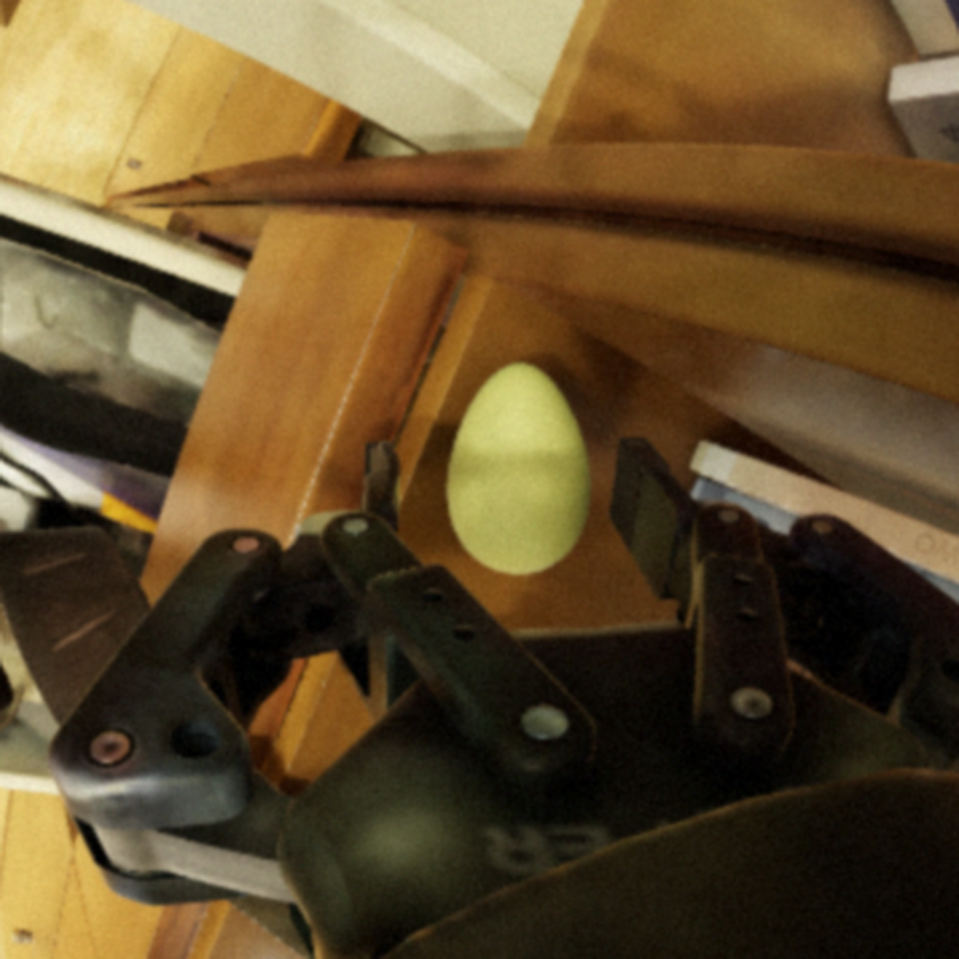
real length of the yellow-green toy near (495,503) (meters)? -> 0.051 m, roughly.
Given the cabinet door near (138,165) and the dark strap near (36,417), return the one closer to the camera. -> The dark strap, by the look of it.
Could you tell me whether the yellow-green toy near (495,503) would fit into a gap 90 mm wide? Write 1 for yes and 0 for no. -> 1
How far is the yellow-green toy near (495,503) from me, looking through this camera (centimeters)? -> Roughly 16.4 cm from the viewpoint.
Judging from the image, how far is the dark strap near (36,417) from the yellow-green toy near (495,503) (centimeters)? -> Around 19.5 cm.
